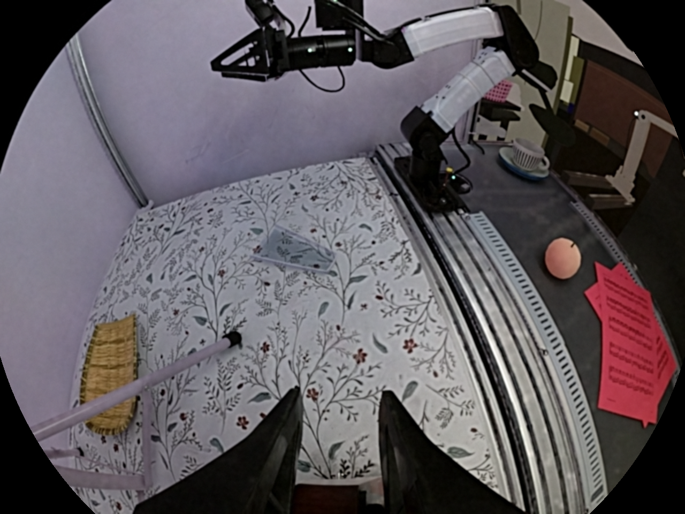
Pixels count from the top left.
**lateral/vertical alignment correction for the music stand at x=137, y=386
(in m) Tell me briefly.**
Just 0.185m to the left and 0.075m down.

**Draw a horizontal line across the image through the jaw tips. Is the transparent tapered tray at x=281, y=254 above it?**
Yes.

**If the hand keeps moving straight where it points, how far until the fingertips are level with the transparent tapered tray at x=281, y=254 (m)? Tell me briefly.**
The transparent tapered tray at x=281, y=254 is 0.304m ahead.

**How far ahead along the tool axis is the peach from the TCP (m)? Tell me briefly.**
0.204m forward.

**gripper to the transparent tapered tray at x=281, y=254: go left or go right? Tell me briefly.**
Left, as far as I can tell.

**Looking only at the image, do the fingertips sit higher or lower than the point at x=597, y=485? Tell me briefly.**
In the image, the fingertips appear higher than the point at x=597, y=485.

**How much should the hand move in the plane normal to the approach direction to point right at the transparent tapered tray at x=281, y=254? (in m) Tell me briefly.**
Go 0.107m to the left and 0.043m down.

